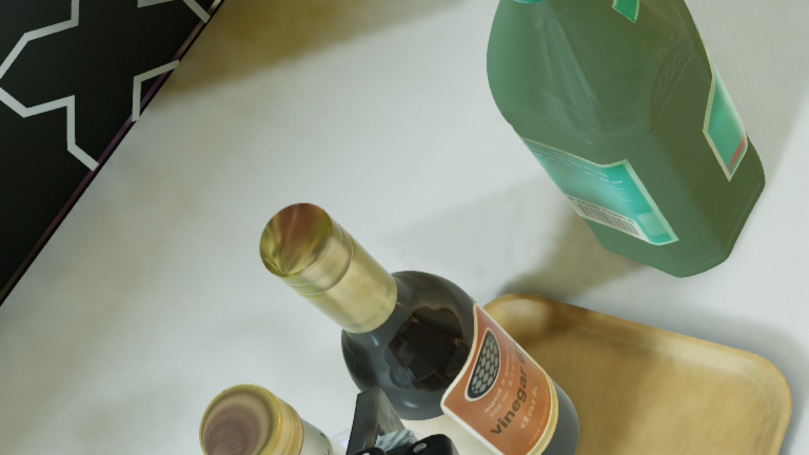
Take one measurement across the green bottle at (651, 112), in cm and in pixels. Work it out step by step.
Real size ≈ 8.4 cm
Edges: (541, 165), (721, 79)
Size in pixels = √((721 - 541)² + (165 - 79)²) = 199 px
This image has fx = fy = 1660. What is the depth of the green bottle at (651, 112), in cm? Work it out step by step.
Depth = focal length · real size / size in pixels = 1660 · 8.4 / 199 = 70.1 cm
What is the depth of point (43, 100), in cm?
90.2
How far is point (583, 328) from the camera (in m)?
0.789
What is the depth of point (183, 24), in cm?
95.6
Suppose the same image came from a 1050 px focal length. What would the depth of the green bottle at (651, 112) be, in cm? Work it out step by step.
Depth = focal length · real size / size in pixels = 1050 · 8.4 / 199 = 44.3 cm
